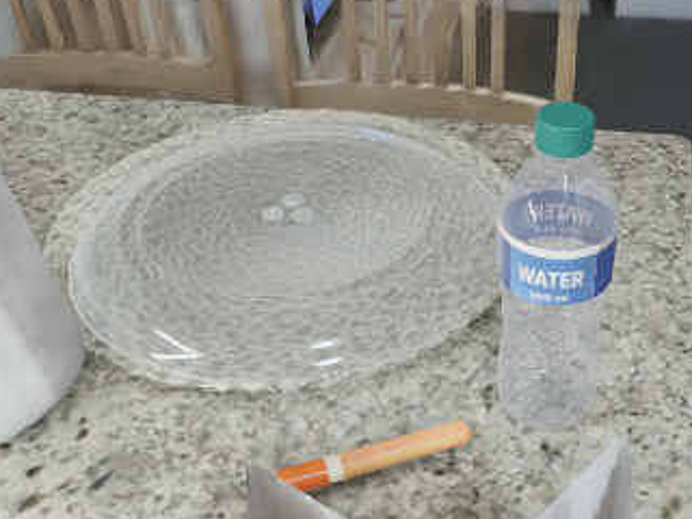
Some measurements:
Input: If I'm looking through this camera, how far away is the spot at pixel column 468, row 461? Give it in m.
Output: 0.503
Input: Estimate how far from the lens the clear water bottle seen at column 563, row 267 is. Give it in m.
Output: 0.430
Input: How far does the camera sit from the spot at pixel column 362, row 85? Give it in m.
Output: 1.406
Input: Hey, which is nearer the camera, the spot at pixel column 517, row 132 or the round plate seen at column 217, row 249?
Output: round plate seen at column 217, row 249
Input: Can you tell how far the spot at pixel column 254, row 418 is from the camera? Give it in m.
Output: 0.556
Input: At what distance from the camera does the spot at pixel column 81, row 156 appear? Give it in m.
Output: 0.845
